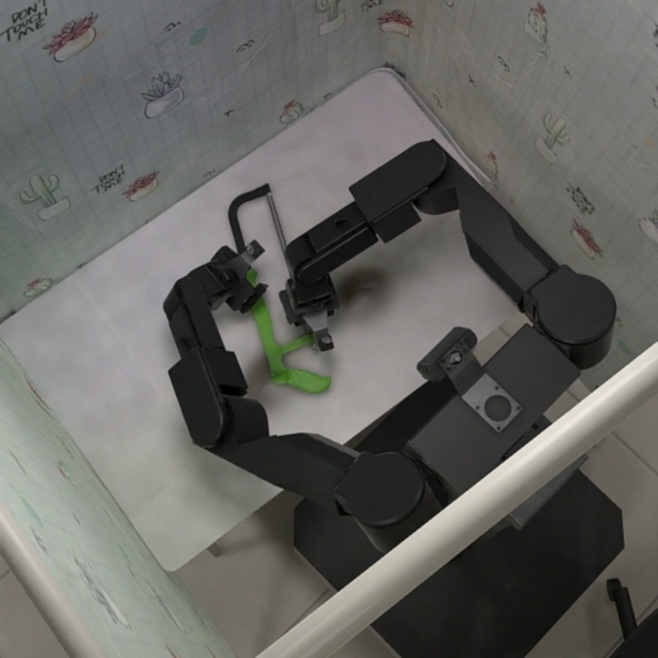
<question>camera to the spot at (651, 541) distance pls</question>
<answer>9.1ft</answer>
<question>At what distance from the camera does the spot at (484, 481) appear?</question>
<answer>2.7ft</answer>
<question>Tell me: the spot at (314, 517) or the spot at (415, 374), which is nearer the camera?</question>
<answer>the spot at (415, 374)</answer>
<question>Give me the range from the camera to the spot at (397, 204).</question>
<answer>5.9ft</answer>
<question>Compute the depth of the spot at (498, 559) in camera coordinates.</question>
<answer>8.2ft</answer>
